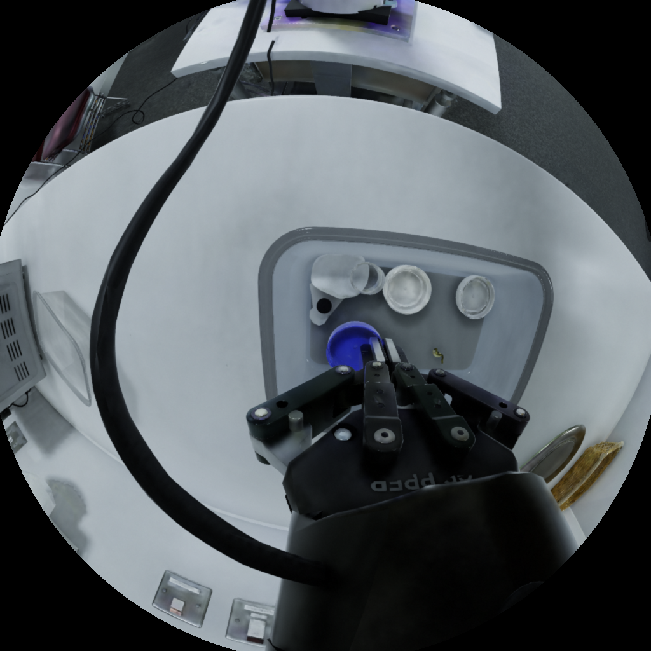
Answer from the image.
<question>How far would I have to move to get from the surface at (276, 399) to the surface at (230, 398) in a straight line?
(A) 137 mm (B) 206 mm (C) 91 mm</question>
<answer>A</answer>
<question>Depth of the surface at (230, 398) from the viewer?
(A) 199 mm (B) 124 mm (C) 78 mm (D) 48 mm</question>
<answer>A</answer>
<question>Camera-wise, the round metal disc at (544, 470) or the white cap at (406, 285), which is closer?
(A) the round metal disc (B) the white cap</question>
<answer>B</answer>
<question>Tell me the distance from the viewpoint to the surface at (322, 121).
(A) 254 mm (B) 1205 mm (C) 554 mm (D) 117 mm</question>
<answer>D</answer>
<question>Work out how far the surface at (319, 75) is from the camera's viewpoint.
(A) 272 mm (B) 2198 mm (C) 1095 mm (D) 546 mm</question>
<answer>A</answer>
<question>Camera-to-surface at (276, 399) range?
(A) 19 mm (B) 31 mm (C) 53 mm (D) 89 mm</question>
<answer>D</answer>
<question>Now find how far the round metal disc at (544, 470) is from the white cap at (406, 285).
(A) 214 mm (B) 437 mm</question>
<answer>B</answer>
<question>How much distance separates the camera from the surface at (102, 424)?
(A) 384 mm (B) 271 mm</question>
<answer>B</answer>
